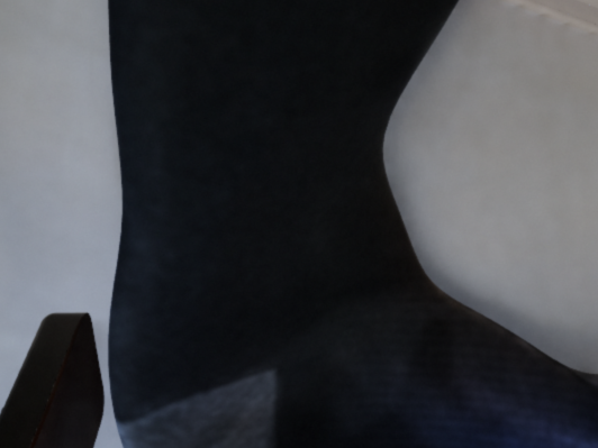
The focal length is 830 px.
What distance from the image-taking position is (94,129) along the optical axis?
0.678ft

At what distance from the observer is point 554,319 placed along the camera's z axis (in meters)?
0.245

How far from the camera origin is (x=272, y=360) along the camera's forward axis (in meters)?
0.206

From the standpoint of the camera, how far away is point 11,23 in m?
0.190

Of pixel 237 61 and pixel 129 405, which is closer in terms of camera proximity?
pixel 237 61

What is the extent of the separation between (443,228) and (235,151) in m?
0.083

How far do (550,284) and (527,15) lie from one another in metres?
0.084

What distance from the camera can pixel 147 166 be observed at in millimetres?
163

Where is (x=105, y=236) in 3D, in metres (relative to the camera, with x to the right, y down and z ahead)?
(-0.053, 0.003, 0.226)

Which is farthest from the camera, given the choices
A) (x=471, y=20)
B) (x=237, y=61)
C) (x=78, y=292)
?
(x=78, y=292)

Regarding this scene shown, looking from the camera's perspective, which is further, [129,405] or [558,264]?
[558,264]

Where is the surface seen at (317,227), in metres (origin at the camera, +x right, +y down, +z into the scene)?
(0.004, 0.001, 0.188)

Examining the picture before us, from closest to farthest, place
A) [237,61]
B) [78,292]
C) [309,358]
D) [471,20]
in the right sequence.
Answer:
1. [237,61]
2. [471,20]
3. [309,358]
4. [78,292]

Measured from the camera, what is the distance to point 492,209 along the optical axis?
0.221 meters

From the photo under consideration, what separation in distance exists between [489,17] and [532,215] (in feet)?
0.194

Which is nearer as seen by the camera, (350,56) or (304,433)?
(350,56)

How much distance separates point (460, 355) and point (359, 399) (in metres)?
0.031

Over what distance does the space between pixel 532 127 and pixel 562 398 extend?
80mm

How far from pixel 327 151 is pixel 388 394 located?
87 mm

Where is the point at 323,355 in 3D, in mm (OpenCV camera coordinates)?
(6, 34, 216)

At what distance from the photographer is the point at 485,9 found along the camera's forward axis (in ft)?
0.618

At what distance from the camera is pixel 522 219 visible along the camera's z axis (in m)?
0.223

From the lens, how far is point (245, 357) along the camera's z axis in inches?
7.89
